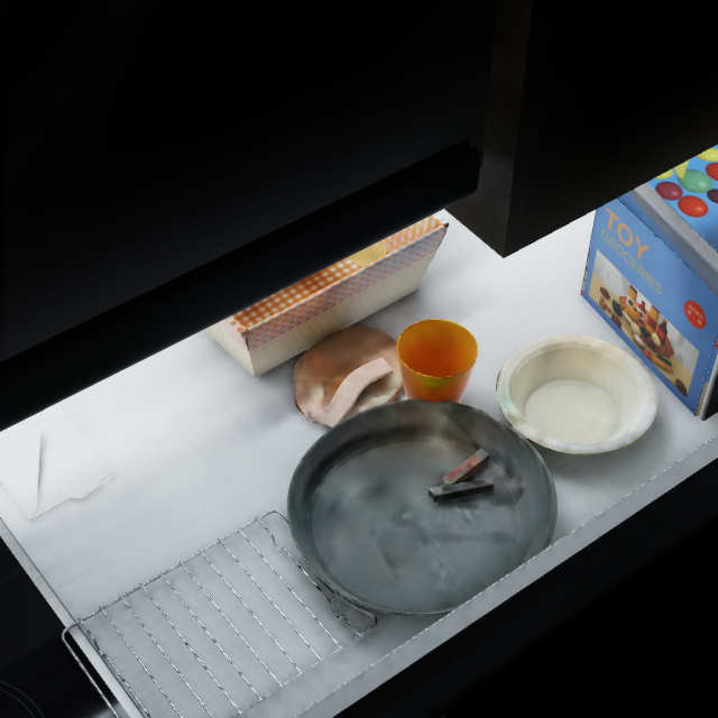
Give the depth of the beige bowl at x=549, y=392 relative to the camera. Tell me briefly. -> The depth is 1.42 meters.
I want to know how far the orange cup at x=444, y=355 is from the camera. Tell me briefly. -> 1.40 meters, roughly.
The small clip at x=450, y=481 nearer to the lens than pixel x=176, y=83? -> No.
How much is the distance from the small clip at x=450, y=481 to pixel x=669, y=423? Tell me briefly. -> roughly 0.24 meters
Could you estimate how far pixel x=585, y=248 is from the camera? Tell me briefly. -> 1.57 meters.
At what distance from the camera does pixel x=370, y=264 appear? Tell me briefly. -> 1.40 meters from the camera.
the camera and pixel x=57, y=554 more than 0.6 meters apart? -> Yes.
